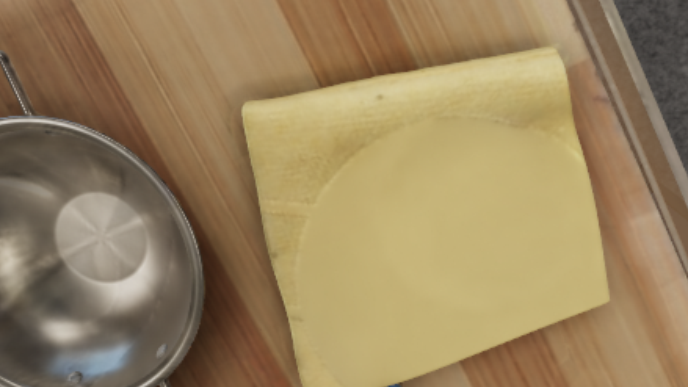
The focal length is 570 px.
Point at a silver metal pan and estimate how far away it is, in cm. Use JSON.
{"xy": [86, 325], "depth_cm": 20.3}
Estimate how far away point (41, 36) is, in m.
0.190
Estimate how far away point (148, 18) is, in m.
0.185
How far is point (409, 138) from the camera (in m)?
0.172
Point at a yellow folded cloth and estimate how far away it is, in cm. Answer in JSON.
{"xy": [496, 190], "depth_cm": 17.8}
